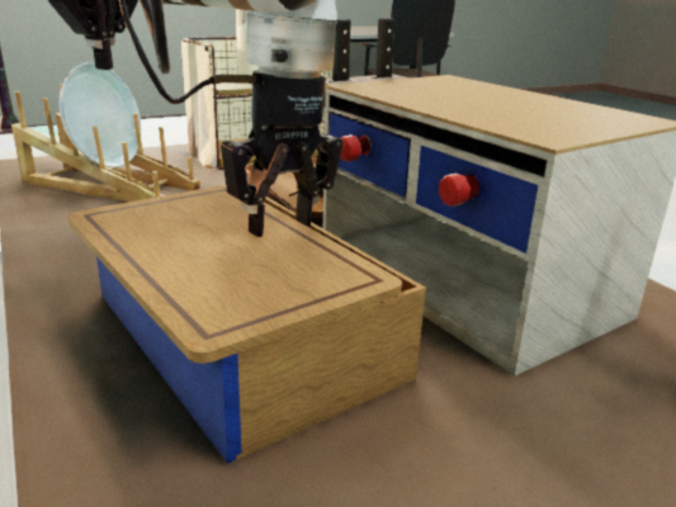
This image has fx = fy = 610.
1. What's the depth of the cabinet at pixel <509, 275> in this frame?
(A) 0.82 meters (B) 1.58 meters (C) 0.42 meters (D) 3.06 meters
A
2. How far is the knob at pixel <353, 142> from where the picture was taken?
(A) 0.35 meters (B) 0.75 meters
B
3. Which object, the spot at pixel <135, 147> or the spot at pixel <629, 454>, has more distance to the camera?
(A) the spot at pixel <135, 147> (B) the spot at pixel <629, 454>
A
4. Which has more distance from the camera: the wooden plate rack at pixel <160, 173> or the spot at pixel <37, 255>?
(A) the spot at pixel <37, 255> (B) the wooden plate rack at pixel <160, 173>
B
